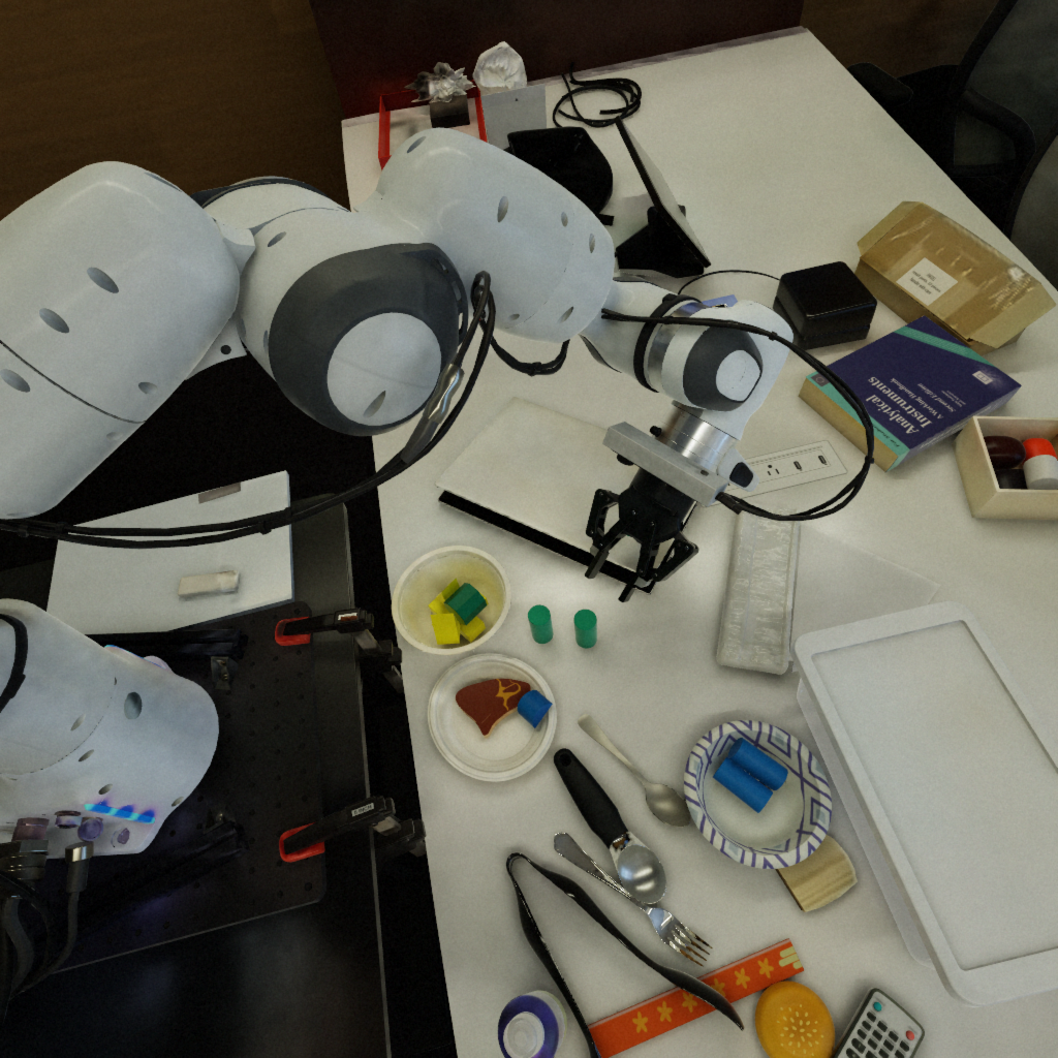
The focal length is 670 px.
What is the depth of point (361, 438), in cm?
210.0
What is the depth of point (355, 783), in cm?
64.9
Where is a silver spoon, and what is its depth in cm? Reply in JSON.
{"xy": [674, 805], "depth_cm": 74.4}
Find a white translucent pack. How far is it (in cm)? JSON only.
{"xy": [742, 642], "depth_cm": 82.0}
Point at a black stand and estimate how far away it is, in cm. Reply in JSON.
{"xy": [654, 247], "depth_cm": 120.7}
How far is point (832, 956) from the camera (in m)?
0.660
